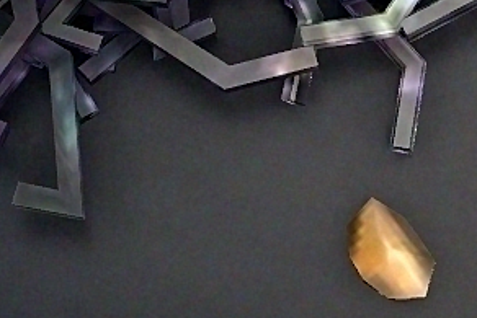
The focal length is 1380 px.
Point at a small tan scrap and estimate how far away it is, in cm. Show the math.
Pixel: (376, 232)
Opposite edges: (356, 213), (420, 298)
Apparent span = sqrt((420 - 356)^2 + (298 - 213)^2) = 106 px
True span: about 1.5 cm
Distance from the camera = focal length * true span / apparent span = 1380 * 1.5 / 106 = 19.5 cm
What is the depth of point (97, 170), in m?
0.211
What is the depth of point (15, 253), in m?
0.206
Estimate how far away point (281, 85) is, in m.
0.214
